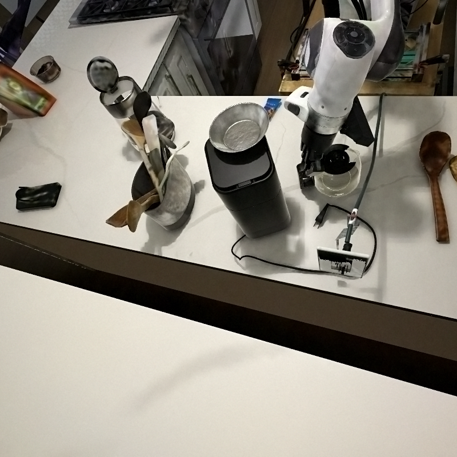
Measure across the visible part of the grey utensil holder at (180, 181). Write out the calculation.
Actual span ≈ 17.8 cm
Opposite edges: (160, 225), (188, 175)
Apparent span = sqrt((188 - 160)^2 + (225 - 175)^2) = 57 px
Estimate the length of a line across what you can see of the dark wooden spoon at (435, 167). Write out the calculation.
Actual span ≈ 23.6 cm
Opposite edges: (435, 131), (435, 223)
Apparent span = 223 - 131 = 92 px
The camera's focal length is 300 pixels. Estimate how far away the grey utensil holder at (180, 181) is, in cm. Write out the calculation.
Depth = focal length * actual span / apparent span = 300 * 17.8 / 57 = 93.7 cm
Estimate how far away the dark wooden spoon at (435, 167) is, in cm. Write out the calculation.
Depth = focal length * actual span / apparent span = 300 * 23.6 / 92 = 77.0 cm
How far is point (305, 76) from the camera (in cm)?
128.2
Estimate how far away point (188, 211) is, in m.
0.901
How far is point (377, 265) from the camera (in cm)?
71.9
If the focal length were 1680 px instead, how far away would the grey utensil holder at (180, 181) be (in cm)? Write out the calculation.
Depth = focal length * actual span / apparent span = 1680 * 17.8 / 57 = 524.6 cm
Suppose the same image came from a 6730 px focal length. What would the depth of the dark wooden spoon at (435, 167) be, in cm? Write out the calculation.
Depth = focal length * actual span / apparent span = 6730 * 23.6 / 92 = 1726.4 cm
